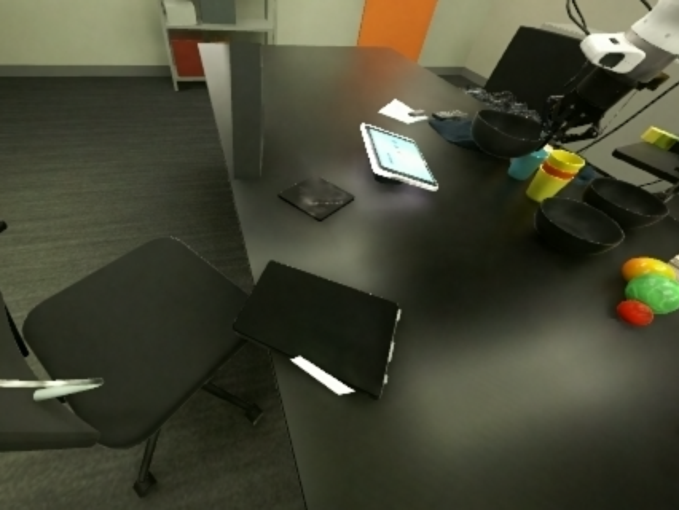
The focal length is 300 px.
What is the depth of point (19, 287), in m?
1.34
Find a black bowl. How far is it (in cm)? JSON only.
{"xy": [499, 142], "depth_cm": 67.7}
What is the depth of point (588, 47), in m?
0.52
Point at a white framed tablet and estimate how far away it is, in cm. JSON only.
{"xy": [407, 160], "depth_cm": 83.4}
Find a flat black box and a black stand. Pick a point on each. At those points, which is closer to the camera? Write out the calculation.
Flat black box: at (319, 338), depth ≈ 47.5 cm
Black stand: at (247, 51), depth ≈ 67.7 cm
Comparison: 47.5 < 67.7
Closer: flat black box
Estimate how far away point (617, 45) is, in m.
0.50
